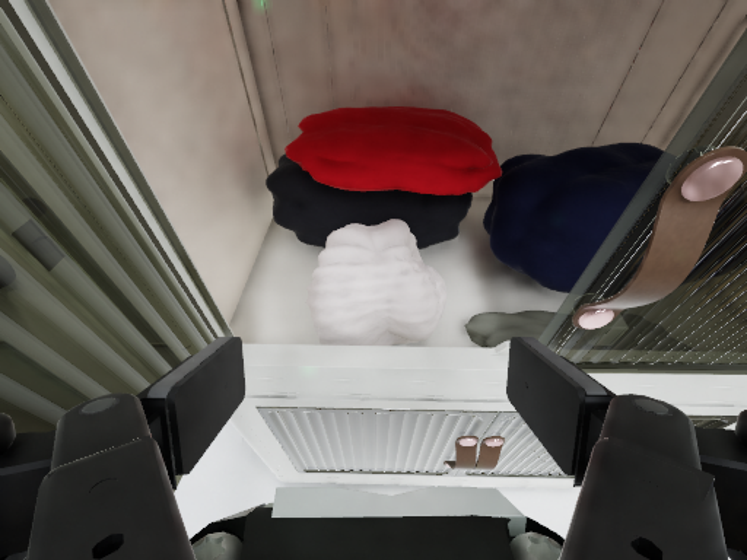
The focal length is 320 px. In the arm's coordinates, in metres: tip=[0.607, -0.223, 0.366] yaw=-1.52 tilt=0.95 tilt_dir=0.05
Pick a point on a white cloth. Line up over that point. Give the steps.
White cloth: at (347, 288)
Where the gripper would land: (374, 520)
Offset right in the image ~ -0.017 m
Offset up in the image ~ 0.080 m
Image right, in the arm's axes = (cos(yaw), sin(yaw)) = (cos(-1.52), sin(-1.52)) = (0.051, -0.999)
Image up, in the arm's axes = (-sin(yaw), cos(yaw)) = (0.999, 0.051)
Move = offset right * image right + offset up * image up = -0.017 * (0.051, -0.999) + 0.080 * (0.999, 0.051) = (0.079, 0.021) m
Target = tip + move = (0.607, -0.223) + (0.079, 0.021) = (0.686, -0.202) m
Distance to move = sqrt(0.079**2 + 0.021**2) = 0.082 m
Lined up to begin with (within 0.02 m)? 0.082 >= 0.02, so no
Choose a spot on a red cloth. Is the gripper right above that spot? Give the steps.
Red cloth: at (425, 165)
Where the gripper would land: (374, 520)
Offset right in the image ~ 0.040 m
Offset up in the image ~ 0.170 m
Image right, in the arm's axes = (cos(yaw), sin(yaw)) = (cos(-1.52), sin(-1.52)) = (0.051, -0.999)
Image up, in the arm's axes = (-sin(yaw), cos(yaw)) = (0.999, 0.051)
Move = offset right * image right + offset up * image up = 0.040 * (0.051, -0.999) + 0.170 * (0.999, 0.051) = (0.172, -0.031) m
Target = tip + move = (0.607, -0.223) + (0.172, -0.031) = (0.779, -0.254) m
Distance to move = sqrt(0.172**2 + (-0.031)**2) = 0.175 m
Lined up (within 0.02 m)? 0.175 >= 0.02, so no
